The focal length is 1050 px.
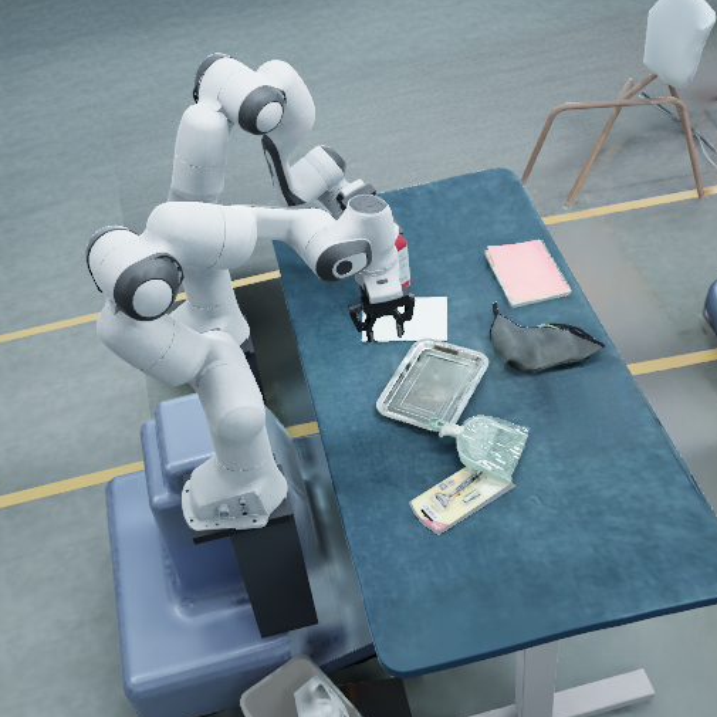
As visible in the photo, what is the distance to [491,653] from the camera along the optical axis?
1931 mm

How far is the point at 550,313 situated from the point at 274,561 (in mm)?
884

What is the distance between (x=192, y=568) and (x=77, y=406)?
1.207m

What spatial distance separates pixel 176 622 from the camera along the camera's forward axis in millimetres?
2538

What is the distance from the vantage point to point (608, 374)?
7.788 ft

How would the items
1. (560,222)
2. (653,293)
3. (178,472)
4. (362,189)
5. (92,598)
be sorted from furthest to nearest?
(560,222)
(653,293)
(92,598)
(362,189)
(178,472)

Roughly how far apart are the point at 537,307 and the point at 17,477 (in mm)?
1769

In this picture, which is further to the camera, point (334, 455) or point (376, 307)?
point (334, 455)

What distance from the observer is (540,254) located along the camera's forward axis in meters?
2.660

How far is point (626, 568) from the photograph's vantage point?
2021 millimetres

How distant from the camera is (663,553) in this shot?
80.21 inches

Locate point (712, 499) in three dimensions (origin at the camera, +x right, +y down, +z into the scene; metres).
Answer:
(1.012, 0.402, 3.015)

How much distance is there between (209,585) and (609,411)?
3.414 feet

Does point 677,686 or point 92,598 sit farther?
point 92,598

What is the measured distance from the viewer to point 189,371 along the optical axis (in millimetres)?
1846

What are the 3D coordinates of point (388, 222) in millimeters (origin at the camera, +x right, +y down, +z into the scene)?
(55, -251, 1928)

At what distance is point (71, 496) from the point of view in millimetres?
3234
